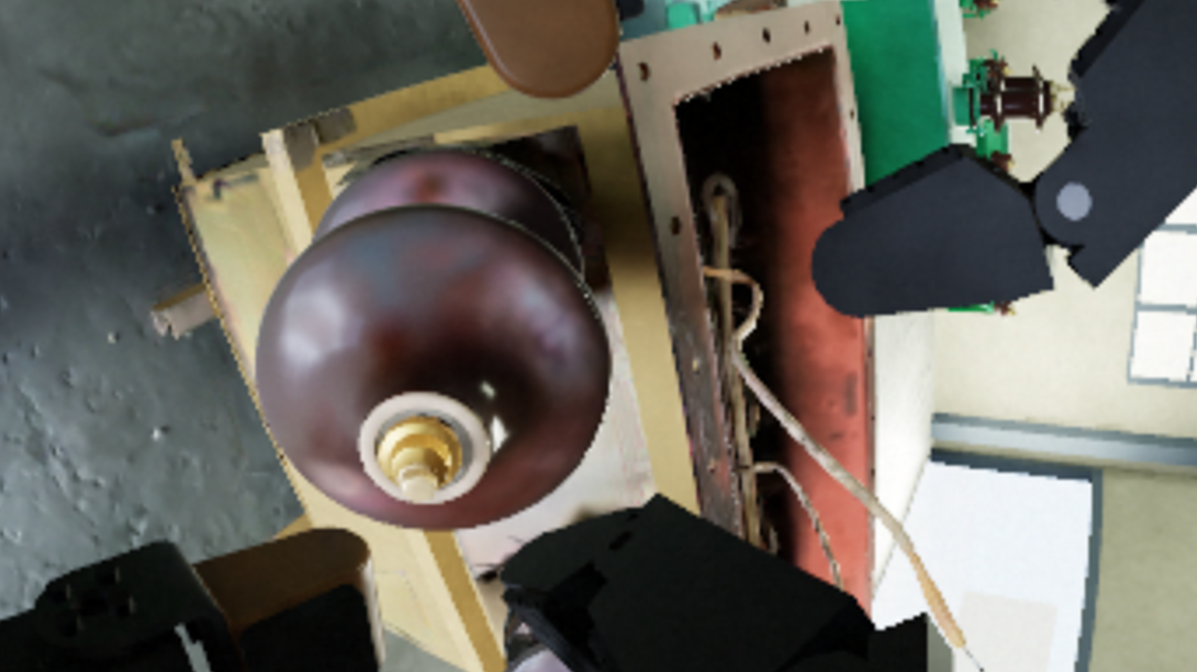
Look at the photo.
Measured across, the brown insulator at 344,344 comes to 12.9 cm.
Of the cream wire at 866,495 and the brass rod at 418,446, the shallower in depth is the brass rod.
